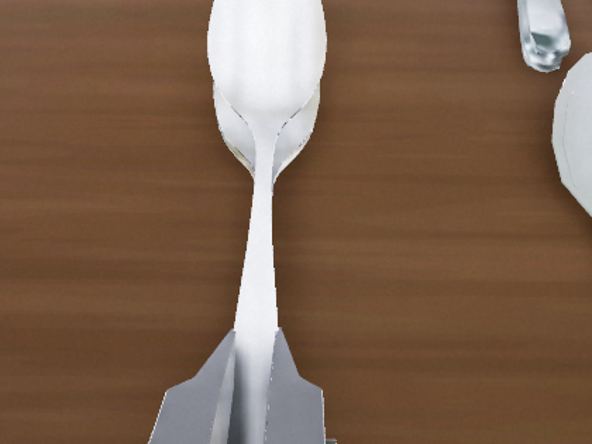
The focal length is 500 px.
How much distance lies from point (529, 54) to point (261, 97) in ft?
0.457

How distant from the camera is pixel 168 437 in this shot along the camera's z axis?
10.3cm

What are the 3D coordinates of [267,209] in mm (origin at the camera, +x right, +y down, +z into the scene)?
(-10, -4, 162)

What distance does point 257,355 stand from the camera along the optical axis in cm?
14.3

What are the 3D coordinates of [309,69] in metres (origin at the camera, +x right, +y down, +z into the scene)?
(0.005, -0.057, 0.185)

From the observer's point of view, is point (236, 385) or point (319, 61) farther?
point (319, 61)

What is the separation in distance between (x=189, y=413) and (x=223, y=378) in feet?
0.044

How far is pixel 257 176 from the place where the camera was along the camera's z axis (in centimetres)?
16.8

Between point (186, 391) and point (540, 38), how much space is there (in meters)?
0.223

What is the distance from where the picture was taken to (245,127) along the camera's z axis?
20.9 centimetres

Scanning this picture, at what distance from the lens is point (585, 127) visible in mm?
207

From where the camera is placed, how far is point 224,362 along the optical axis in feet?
0.421

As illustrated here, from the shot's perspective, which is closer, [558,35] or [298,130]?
[298,130]

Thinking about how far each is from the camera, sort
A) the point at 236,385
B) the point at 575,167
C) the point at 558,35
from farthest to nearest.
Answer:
the point at 558,35 → the point at 575,167 → the point at 236,385

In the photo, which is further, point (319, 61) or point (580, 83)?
point (580, 83)

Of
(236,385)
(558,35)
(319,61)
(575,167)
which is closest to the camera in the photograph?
(236,385)

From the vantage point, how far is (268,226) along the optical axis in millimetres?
160

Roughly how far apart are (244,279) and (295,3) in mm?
108

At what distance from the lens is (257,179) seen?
0.168 m

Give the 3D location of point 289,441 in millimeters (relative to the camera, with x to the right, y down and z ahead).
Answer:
(-1, 45, 102)

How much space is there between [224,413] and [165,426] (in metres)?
0.020

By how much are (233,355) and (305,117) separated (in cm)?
10.7

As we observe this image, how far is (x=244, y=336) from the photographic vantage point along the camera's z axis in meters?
0.145
